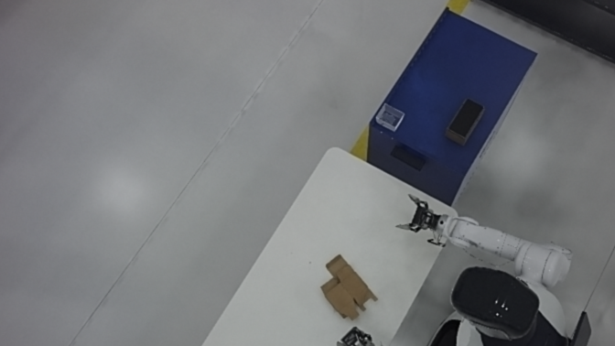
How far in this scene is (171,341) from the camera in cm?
317.8

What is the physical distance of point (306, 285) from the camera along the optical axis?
252.6 centimetres

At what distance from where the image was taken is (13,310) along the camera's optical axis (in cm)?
327.6

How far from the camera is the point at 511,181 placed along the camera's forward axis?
11.065 ft

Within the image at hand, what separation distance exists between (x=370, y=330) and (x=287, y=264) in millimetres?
401

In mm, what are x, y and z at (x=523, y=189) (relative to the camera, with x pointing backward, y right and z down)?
(-3353, 1102, 86)

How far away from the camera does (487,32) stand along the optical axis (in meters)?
2.716

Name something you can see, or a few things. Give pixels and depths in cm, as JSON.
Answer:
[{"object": "brown cardboard carton", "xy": [339, 299], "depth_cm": 247.6}, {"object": "clear plastic box", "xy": [395, 114], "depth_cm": 259.1}]

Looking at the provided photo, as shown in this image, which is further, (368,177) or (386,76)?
(386,76)

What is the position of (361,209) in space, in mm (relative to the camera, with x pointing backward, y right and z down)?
(-2626, 212, 143)

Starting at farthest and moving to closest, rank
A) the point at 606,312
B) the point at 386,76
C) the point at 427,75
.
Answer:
the point at 386,76 > the point at 606,312 > the point at 427,75

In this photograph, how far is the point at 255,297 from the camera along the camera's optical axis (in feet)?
8.269

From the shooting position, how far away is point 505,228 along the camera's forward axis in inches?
129.38

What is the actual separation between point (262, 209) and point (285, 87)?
70.6 cm

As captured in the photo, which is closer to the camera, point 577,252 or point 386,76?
point 577,252

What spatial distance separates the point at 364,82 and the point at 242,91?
2.207 ft

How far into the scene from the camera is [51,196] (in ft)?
11.424

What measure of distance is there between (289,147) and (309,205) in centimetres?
90.9
